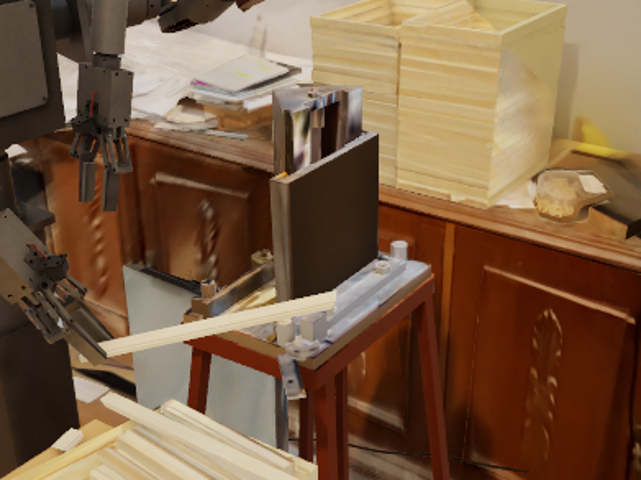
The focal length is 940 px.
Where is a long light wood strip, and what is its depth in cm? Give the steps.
Pixel: (166, 335)
Endpoints: (103, 350), (335, 299)
Apparent size = √((335 - 103)² + (350 - 299)²) = 238 px
Actual size ≈ 30.9 cm
Depth = focal length × actual size / apparent size = 940 × 30.9 / 238 = 122.0 cm
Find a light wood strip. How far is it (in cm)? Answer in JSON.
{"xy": [205, 444], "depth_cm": 119.7}
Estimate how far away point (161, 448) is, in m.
1.219
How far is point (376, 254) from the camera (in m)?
1.513
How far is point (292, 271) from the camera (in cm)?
132.8
